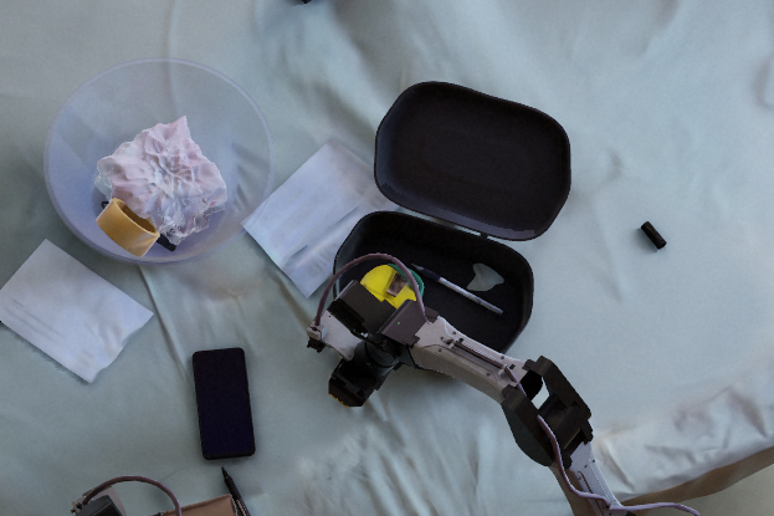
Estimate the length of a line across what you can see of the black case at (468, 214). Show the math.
Physical size ~ 25.4 cm
Endpoints: (375, 183), (537, 237)
Apparent size = sqrt((537 - 375)**2 + (237 - 183)**2) = 171 px
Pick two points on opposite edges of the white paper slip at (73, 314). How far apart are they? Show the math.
Physical size ~ 20.1 cm
Endpoints: (15, 274), (122, 349)
Apparent size = sqrt((122 - 15)**2 + (349 - 274)**2) = 131 px
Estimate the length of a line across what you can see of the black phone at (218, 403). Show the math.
Physical size ~ 7.6 cm
Endpoints: (197, 406), (249, 400)
Apparent size = sqrt((249 - 197)**2 + (406 - 400)**2) = 52 px
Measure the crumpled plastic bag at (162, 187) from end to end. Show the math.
Physical size ~ 16.3 cm
Endpoints: (133, 140), (191, 232)
Apparent size = sqrt((191 - 133)**2 + (232 - 140)**2) = 109 px
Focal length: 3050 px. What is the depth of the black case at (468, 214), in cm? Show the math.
Distance = focal length * physical size / apparent size = 3050 * 25.4 / 171 = 453.0 cm
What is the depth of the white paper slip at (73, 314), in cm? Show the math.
Distance = focal length * physical size / apparent size = 3050 * 20.1 / 131 = 468.0 cm
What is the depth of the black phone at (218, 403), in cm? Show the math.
Distance = focal length * physical size / apparent size = 3050 * 7.6 / 52 = 445.8 cm
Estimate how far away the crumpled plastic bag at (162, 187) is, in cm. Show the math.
Distance = focal length * physical size / apparent size = 3050 * 16.3 / 109 = 456.1 cm
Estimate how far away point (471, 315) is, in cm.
455.9
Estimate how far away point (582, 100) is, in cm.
471.7
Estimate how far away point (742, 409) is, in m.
4.537
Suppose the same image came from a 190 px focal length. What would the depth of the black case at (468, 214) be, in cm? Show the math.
Distance = focal length * physical size / apparent size = 190 * 25.4 / 171 = 28.2 cm
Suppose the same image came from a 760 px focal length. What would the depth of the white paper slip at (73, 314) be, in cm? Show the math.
Distance = focal length * physical size / apparent size = 760 * 20.1 / 131 = 116.6 cm
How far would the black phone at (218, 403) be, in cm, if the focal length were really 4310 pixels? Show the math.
Distance = focal length * physical size / apparent size = 4310 * 7.6 / 52 = 629.9 cm
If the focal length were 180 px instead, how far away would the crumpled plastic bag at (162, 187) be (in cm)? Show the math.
Distance = focal length * physical size / apparent size = 180 * 16.3 / 109 = 26.9 cm
